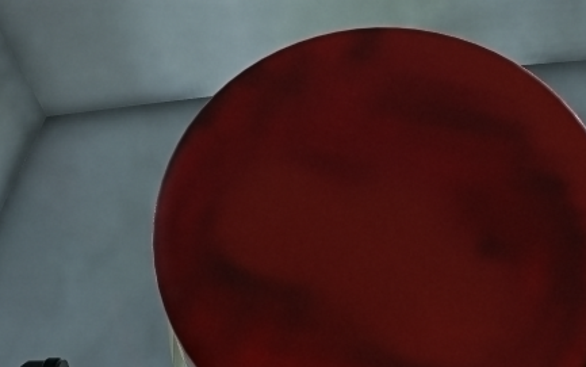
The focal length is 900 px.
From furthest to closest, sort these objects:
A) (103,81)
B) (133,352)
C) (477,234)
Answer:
(103,81), (133,352), (477,234)

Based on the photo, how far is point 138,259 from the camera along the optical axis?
0.287 metres

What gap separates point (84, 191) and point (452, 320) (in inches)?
8.18

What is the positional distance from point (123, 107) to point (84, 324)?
0.077 metres

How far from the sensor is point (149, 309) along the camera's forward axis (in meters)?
0.279

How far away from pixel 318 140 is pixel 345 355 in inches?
1.19

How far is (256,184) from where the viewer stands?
12.1cm

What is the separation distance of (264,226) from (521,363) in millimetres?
37

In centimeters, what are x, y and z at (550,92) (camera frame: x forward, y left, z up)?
(12.5, -3.6, 1.3)

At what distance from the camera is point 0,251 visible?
0.290m

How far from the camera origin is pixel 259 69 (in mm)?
130

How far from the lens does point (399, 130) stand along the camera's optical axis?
0.124 metres

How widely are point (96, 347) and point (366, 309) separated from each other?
178mm

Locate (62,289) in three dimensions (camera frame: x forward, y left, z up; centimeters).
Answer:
(28.3, 7.1, -3.2)

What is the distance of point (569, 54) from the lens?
1.020 feet

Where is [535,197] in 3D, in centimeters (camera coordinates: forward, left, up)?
(11.8, -3.2, -0.2)

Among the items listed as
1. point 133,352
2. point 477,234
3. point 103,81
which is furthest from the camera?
point 103,81

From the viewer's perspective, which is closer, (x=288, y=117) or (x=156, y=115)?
(x=288, y=117)

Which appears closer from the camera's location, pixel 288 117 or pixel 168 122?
pixel 288 117

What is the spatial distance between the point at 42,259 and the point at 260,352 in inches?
7.57

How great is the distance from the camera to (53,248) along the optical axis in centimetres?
28.9

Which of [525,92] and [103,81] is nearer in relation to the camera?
[525,92]

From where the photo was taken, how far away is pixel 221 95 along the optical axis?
0.421ft
